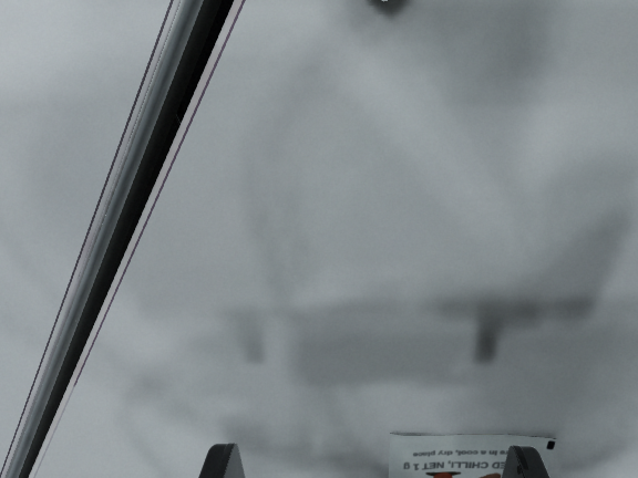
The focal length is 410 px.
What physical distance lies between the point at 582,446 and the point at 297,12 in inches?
6.78

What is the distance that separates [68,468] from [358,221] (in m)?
0.151

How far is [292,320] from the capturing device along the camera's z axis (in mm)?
133

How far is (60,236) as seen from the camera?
0.128 metres

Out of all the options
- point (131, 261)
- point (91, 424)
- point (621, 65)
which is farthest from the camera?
point (91, 424)

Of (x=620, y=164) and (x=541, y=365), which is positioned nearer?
(x=620, y=164)

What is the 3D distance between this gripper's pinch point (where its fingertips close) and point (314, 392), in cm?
3.4

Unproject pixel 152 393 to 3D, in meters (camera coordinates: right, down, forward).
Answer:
(-0.057, 0.054, 0.150)

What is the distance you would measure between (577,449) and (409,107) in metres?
0.141

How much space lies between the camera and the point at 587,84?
9.6 centimetres

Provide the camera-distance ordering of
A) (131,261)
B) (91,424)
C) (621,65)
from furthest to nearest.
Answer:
1. (91,424)
2. (131,261)
3. (621,65)

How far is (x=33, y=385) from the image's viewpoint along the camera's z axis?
0.502 ft

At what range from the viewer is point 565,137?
0.102 metres

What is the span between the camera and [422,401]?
0.465 ft

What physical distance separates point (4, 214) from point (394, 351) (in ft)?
0.399

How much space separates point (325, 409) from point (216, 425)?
0.040 m

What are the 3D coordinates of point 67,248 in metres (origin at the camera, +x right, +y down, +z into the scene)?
(-0.073, 0.003, 0.129)

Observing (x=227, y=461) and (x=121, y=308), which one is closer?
(x=227, y=461)

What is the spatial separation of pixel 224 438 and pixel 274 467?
0.075ft

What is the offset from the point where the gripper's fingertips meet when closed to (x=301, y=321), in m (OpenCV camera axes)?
(-0.020, -0.030, 0.019)

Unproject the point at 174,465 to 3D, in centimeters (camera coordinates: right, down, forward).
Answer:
(-5.4, 8.6, 16.5)

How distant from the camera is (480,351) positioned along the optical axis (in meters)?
0.131

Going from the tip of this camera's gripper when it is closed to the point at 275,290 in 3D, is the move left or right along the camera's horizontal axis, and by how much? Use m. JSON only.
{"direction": "left", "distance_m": 0.028}

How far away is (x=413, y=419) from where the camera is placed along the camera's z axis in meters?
0.146

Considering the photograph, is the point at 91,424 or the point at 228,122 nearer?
the point at 228,122

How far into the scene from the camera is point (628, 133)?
10.0 centimetres

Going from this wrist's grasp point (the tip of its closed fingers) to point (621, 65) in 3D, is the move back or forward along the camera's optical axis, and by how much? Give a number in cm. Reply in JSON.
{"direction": "back", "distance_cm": 2.0}
